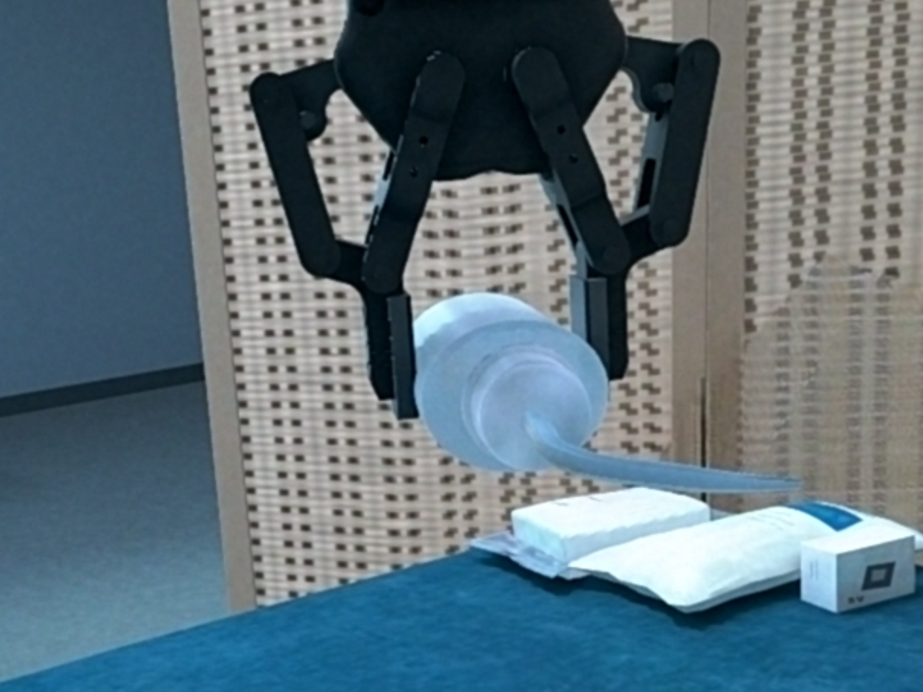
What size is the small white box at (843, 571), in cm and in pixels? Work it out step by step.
Actual size ≈ 6.4 cm
Edge pixels: (801, 581), (915, 556)
Size in pixels = √((915 − 801)² + (581 − 556)²) = 117 px
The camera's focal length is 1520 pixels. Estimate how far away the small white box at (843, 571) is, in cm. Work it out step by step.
Distance from the camera = focal length × actual size / size in pixels = 1520 × 6.4 / 117 = 83.1 cm
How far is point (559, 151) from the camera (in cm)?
43.2
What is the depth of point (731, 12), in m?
1.32
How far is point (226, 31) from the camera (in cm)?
151.7
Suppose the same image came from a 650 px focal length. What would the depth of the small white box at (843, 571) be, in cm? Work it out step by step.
Distance from the camera = focal length × actual size / size in pixels = 650 × 6.4 / 117 = 35.6 cm
